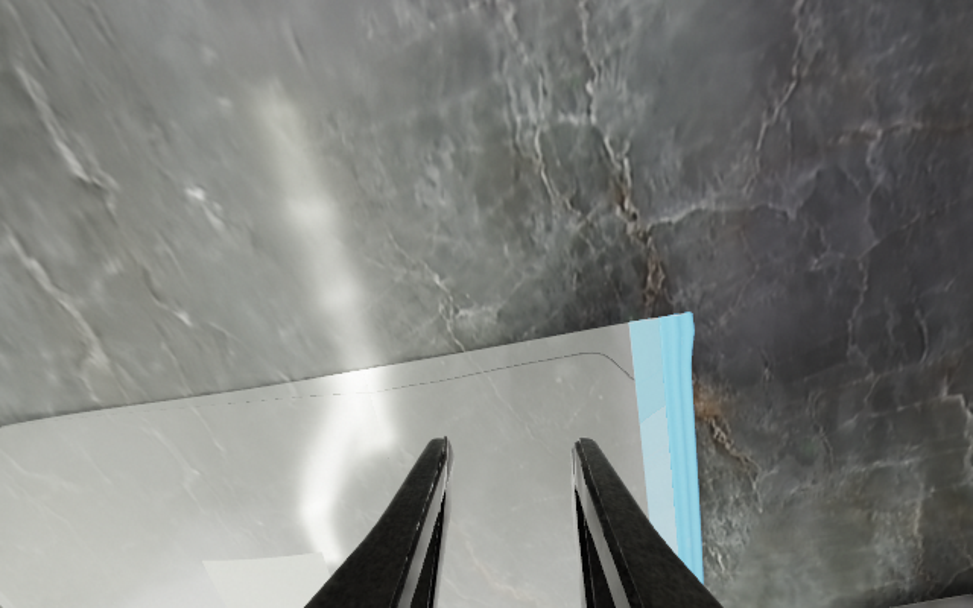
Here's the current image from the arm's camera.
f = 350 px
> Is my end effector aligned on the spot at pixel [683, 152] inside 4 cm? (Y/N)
N
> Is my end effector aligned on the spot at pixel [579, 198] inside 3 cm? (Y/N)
N
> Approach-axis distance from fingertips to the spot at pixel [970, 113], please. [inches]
1.7 in
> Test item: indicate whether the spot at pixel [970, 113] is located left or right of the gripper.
Right
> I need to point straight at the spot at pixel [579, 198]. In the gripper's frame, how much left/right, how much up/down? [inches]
Right: 0.8 in; up: 2.4 in
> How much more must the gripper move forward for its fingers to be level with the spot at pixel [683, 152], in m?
0.042 m
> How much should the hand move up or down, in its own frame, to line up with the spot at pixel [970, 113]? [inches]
Up: 3.2 in
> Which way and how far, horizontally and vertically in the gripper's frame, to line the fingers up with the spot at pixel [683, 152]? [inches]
Right: 1.8 in; up: 2.8 in
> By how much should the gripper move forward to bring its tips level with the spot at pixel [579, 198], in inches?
1.6 in
